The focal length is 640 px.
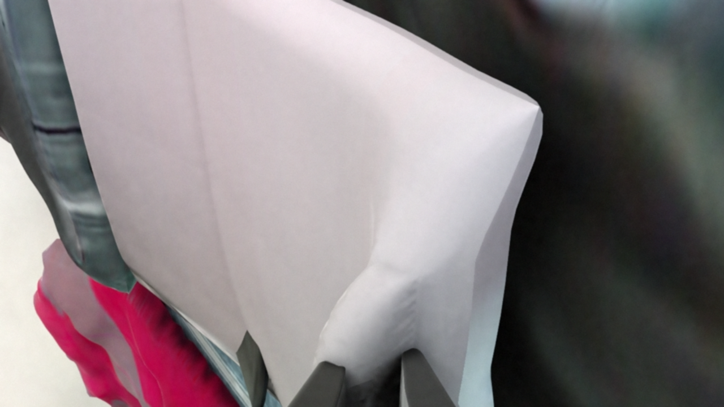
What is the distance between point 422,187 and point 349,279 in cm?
5.5

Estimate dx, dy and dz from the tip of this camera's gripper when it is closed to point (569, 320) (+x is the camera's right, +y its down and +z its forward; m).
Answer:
(0.036, -0.009, 0.004)

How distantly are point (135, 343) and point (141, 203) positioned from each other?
0.336m

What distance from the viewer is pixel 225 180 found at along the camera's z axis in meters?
0.219

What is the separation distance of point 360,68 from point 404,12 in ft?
0.113

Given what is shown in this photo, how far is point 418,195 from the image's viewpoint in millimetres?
100

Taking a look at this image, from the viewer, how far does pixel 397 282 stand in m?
0.100

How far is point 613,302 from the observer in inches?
4.16

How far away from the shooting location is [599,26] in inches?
3.77

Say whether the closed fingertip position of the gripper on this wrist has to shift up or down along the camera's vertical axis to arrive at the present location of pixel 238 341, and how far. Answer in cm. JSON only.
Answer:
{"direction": "down", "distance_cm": 3.6}

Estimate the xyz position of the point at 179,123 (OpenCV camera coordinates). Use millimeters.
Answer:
(-67, -29, 236)

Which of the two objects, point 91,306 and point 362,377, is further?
point 91,306

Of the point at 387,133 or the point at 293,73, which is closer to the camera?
the point at 387,133

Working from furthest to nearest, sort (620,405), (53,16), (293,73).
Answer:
(53,16)
(293,73)
(620,405)

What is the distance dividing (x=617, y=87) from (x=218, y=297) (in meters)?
0.227

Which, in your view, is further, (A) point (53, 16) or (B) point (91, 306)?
(B) point (91, 306)

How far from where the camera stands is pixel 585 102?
0.101 m

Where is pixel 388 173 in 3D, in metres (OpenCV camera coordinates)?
(0.004, -0.005, 0.107)

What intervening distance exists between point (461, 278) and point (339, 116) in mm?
45

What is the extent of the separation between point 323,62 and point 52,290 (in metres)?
0.591

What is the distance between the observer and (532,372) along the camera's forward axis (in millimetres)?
141

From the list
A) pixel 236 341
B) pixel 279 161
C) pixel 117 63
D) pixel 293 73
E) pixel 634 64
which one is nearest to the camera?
pixel 634 64

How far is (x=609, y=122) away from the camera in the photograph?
97 millimetres

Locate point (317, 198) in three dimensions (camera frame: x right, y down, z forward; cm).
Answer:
(-1.1, -0.1, 15.4)

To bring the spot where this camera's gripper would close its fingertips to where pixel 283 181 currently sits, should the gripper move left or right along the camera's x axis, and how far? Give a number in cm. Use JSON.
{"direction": "left", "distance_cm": 2.3}

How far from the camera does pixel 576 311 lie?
0.116m

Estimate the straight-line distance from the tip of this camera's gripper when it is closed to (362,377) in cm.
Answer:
1.3
